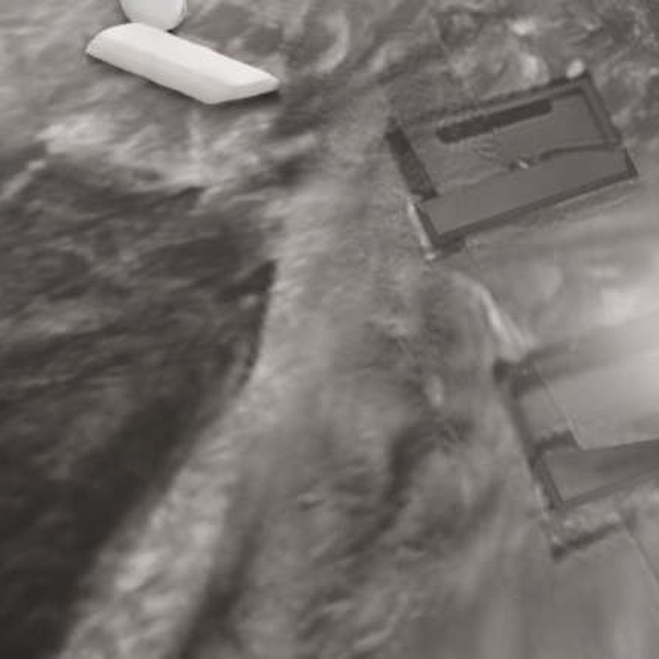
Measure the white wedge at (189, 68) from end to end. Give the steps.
True span ≈ 15.1 cm
Edges: (100, 32), (256, 95)
Span in pixels = √((256 − 100)² + (95 − 32)²) = 168 px
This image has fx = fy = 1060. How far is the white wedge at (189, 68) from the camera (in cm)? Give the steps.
Distance from the camera = focal length × true span / span in pixels = 1060 × 15.1 / 168 = 95.3 cm
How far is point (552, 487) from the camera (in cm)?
92.6
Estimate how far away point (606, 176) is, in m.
1.024
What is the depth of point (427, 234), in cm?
98.0
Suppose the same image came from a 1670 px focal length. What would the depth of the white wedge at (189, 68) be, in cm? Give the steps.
Distance from the camera = focal length × true span / span in pixels = 1670 × 15.1 / 168 = 150.1 cm
